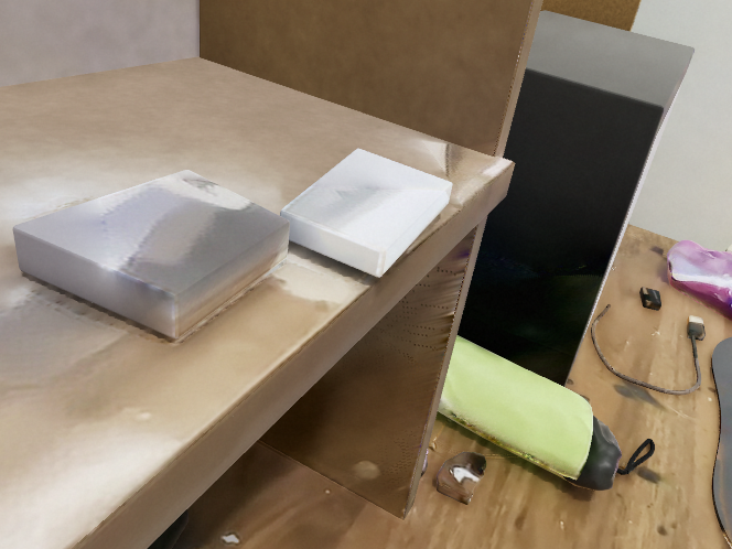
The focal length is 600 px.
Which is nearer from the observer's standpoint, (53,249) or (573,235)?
(53,249)

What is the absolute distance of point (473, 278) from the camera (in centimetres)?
45.8

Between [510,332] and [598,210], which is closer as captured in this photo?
[598,210]

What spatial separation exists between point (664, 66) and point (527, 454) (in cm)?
33.3

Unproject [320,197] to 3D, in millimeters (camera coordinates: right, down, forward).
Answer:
(-12, -20, 156)

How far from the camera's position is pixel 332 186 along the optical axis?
0.533 ft

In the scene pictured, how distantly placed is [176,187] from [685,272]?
61.7cm

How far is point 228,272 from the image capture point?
0.415 feet

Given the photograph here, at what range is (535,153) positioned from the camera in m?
0.391

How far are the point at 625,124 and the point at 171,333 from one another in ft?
1.069

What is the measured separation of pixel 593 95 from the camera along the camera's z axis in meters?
0.356

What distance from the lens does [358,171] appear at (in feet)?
0.570

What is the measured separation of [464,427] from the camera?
0.421 metres

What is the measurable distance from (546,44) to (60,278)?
436mm

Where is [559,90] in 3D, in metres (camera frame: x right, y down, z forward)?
(0.124, -0.118, 0.366)

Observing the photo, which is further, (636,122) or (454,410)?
(454,410)

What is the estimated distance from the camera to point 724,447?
17.27 inches
